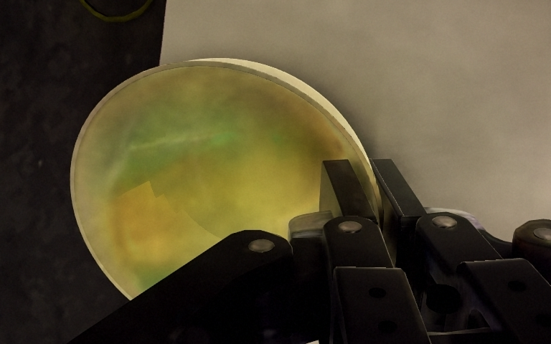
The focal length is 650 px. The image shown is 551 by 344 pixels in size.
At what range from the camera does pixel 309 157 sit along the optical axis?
0.19 m

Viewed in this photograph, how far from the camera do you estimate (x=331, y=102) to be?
185 mm

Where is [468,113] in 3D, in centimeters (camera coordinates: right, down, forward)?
(5.2, -1.6, 17.5)

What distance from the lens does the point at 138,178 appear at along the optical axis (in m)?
0.19

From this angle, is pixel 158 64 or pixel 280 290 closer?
pixel 280 290

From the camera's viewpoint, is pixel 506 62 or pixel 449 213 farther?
pixel 506 62

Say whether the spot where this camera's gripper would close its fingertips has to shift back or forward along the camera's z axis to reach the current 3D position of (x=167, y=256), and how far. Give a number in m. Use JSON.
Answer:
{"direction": "forward", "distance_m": 0.020}

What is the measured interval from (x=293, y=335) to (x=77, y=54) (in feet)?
3.45

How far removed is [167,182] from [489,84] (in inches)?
3.77

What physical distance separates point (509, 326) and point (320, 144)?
0.10 meters

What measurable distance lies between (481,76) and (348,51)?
0.117 ft

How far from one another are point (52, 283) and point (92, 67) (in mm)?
476

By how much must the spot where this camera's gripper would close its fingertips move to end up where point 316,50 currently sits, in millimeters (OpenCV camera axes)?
(-10, -39, 6)

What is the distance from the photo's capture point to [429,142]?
18.1 cm

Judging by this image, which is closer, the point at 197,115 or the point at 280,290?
the point at 280,290

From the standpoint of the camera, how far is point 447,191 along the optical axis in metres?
0.18

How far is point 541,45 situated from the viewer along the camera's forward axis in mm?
164

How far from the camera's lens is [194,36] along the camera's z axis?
190mm

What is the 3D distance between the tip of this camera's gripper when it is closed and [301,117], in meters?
0.03

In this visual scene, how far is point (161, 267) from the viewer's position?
193 millimetres

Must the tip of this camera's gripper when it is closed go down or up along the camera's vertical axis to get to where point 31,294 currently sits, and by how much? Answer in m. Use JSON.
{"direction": "down", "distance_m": 0.247}

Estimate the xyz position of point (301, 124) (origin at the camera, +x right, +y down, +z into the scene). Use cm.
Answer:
(0.7, -1.3, 18.5)

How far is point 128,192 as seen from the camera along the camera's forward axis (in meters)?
0.19

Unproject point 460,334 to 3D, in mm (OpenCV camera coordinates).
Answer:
(29, 26, 102)

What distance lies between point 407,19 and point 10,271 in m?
1.32

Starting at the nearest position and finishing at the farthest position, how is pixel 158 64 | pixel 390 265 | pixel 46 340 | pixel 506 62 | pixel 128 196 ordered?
pixel 390 265
pixel 506 62
pixel 128 196
pixel 158 64
pixel 46 340

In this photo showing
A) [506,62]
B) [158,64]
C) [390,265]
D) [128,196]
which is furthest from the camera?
[158,64]
